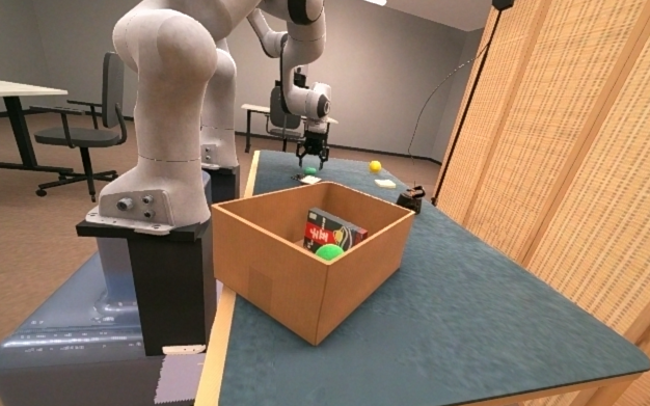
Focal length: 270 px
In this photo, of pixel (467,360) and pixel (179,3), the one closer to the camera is pixel (467,360).
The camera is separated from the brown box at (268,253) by 14.7 in.
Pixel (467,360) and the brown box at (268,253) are 13.0 in apart.
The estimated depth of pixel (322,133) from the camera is 42.7 in.
